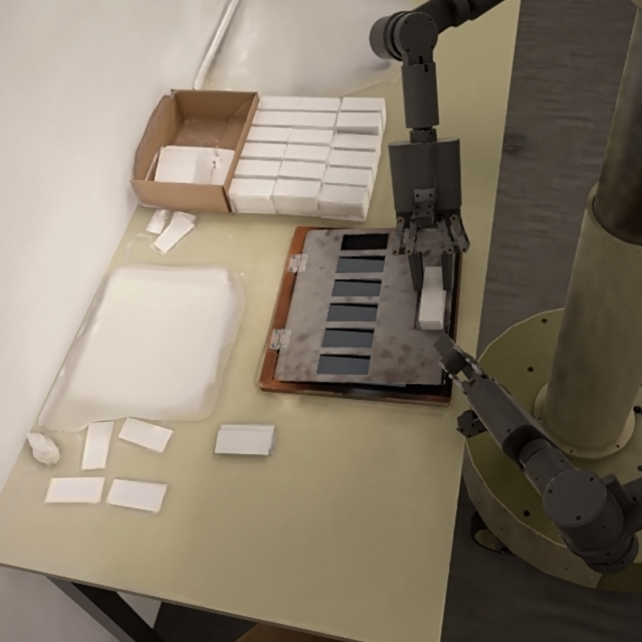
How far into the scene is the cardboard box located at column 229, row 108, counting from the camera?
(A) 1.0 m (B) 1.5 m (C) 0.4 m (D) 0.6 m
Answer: B
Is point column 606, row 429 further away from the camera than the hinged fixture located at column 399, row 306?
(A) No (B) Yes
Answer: B
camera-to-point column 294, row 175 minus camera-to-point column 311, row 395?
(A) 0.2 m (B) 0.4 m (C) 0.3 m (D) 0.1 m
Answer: A
